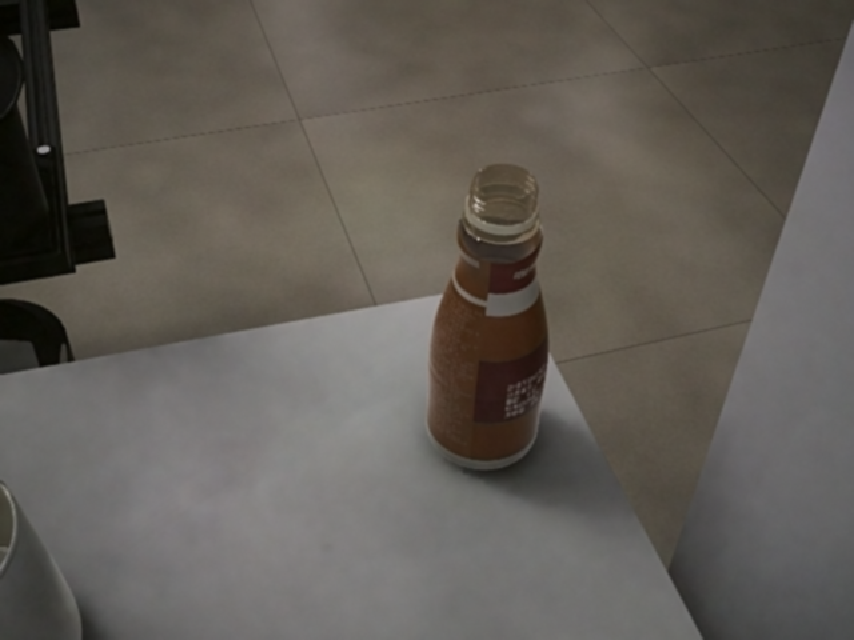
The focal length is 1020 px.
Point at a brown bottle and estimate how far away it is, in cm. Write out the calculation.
Position in the image: (501, 295)
Edge pixels: (436, 314), (546, 318)
Size in pixels = √((546 - 436)² + (318 - 314)²) = 110 px
Real size ≈ 5.2 cm
Depth = focal length · real size / size in pixels = 1020 · 5.2 / 110 = 48.2 cm
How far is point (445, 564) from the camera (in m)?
0.48
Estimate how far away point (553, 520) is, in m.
0.51
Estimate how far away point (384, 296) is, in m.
1.73
